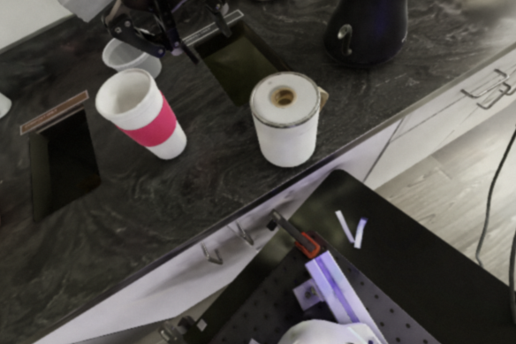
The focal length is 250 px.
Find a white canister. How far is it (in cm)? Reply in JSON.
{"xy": [287, 142], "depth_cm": 35.0}
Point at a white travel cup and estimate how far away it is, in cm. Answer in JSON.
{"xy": [152, 118], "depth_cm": 37.5}
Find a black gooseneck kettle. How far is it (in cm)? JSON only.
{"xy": [365, 27], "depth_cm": 43.3}
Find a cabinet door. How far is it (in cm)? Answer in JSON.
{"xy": [411, 149], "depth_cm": 81.5}
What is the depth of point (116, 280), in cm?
39.5
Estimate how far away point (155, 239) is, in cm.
41.4
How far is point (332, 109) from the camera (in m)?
0.463
